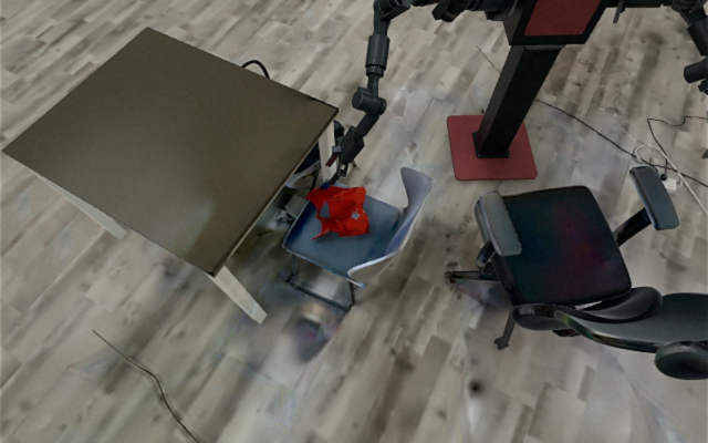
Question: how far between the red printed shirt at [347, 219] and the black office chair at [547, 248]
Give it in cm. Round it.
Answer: That's roughly 80 cm.

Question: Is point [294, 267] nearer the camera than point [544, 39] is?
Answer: no

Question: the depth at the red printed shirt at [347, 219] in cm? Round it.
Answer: The camera is 161 cm from the red printed shirt at [347, 219].

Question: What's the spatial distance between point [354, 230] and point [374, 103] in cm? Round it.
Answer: Approximately 52 cm.

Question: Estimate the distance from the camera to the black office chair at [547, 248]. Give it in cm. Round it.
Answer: About 159 cm from the camera.

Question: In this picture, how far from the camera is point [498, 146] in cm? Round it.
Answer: Close to 226 cm.

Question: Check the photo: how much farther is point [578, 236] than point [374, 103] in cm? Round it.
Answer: Point [578, 236] is 33 cm farther back.

